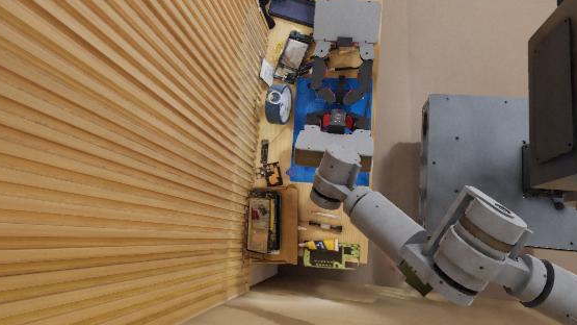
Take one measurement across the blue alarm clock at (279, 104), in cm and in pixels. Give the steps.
Physical size ≈ 11.6 cm
Edges: (279, 83), (279, 124)
Size in pixels = 124 - 83 = 41 px
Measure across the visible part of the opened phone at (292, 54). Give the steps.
Physical size ≈ 16.3 cm
Edges: (282, 81), (301, 33)
Size in pixels = √((301 - 282)² + (81 - 33)²) = 52 px
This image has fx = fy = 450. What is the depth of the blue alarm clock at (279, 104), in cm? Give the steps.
Distance = focal length · physical size / size in pixels = 450 · 11.6 / 41 = 127.3 cm
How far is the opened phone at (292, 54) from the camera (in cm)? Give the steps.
Distance = focal length · physical size / size in pixels = 450 · 16.3 / 52 = 141.1 cm
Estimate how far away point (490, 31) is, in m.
2.07
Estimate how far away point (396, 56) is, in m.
2.12
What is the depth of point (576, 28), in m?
0.75
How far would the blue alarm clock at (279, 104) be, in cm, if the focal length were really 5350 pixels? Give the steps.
Distance = focal length · physical size / size in pixels = 5350 · 11.6 / 41 = 1513.7 cm
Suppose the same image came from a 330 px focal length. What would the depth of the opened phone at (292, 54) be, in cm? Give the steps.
Distance = focal length · physical size / size in pixels = 330 · 16.3 / 52 = 103.4 cm
